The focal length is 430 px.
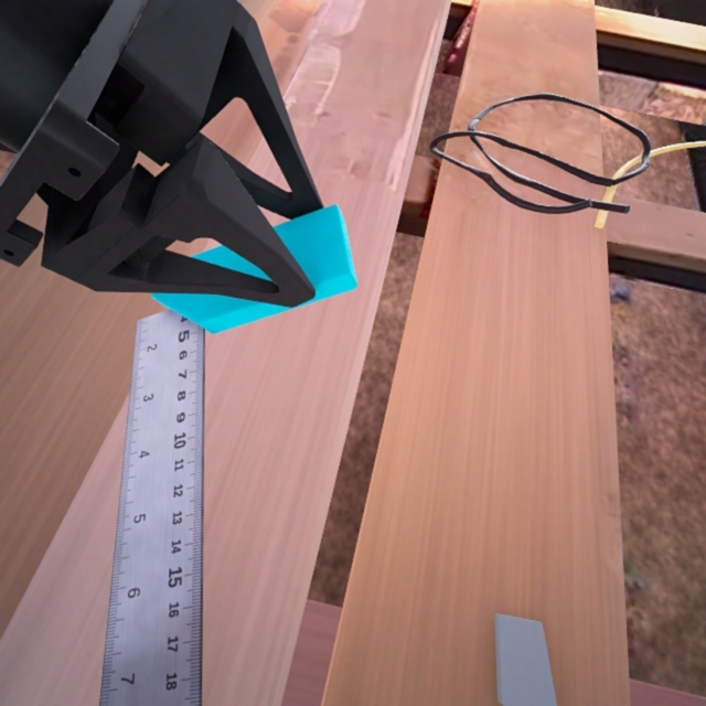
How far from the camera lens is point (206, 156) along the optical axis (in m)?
0.11

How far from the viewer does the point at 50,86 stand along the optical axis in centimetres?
10.7

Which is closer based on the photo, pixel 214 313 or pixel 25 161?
pixel 25 161

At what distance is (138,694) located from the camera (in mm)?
141

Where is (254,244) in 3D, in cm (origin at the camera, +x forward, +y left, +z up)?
(13.7, 3.1, 3.4)

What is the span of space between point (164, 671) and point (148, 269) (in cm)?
13.3

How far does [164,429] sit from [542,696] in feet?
0.93

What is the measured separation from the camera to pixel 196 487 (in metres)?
0.17

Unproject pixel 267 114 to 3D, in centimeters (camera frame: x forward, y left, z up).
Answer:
(16.3, 3.2, 9.0)

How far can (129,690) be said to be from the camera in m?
0.14

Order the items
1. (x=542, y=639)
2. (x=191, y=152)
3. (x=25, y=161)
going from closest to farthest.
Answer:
(x=25, y=161) < (x=191, y=152) < (x=542, y=639)

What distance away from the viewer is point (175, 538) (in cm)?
15.9

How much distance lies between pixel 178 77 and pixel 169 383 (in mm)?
120

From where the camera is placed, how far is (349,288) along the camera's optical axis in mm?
188

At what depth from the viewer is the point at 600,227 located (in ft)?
1.55

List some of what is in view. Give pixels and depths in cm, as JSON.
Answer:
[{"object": "grey rectangular slab", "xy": [523, 643], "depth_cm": 28.3}]

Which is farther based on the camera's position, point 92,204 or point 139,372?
point 139,372
